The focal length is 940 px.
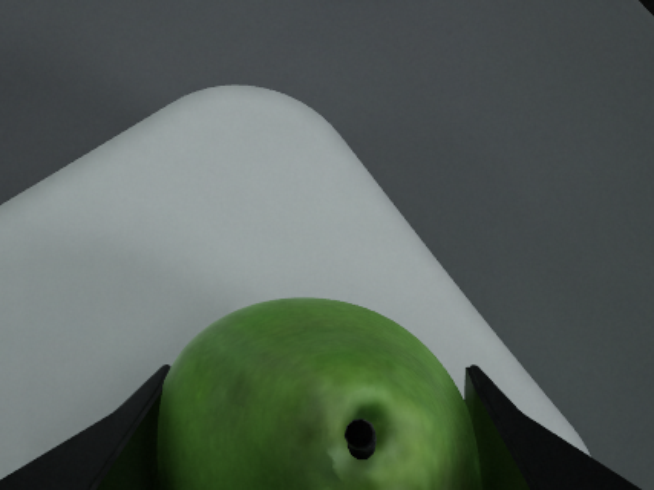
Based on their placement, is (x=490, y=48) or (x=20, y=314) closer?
(x=20, y=314)

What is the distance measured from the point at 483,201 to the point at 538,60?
0.079 metres

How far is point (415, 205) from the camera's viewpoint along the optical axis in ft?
1.289

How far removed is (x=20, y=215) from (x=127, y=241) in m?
0.029

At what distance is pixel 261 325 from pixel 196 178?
92 mm

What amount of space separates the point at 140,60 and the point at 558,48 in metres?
0.193

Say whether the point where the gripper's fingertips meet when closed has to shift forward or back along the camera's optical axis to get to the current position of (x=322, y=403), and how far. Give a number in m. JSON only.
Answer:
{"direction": "back", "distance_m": 0.060}

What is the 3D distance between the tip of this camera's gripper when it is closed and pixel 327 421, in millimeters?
62

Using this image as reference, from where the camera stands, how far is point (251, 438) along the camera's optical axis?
16.2 centimetres

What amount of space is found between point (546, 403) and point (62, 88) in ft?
0.714

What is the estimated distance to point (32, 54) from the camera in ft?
1.200

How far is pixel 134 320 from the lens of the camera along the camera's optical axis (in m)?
0.251

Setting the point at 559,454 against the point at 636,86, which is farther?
the point at 636,86

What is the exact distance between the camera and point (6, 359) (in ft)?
0.786

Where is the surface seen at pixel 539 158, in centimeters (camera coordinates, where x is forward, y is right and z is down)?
(41.7, 9.5, -3.9)

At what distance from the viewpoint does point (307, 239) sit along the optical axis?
0.272 meters

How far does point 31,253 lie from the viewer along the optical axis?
249 mm

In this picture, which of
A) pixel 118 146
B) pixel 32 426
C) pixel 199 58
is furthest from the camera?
pixel 199 58

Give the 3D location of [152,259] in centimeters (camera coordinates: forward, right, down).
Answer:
(25.7, -4.8, 0.4)

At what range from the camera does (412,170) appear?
0.397 metres

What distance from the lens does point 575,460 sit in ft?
0.530

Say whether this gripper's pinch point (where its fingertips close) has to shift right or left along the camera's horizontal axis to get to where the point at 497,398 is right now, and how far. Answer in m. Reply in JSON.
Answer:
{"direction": "right", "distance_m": 0.035}

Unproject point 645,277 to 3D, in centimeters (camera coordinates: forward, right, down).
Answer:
(41.4, 14.1, 1.5)

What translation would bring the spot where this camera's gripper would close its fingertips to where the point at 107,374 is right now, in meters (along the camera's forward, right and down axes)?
(0.034, -0.057, 0.001)

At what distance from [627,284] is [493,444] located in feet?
0.833

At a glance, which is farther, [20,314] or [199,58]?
[199,58]

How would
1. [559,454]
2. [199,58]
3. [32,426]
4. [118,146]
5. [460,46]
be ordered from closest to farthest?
1. [559,454]
2. [32,426]
3. [118,146]
4. [199,58]
5. [460,46]
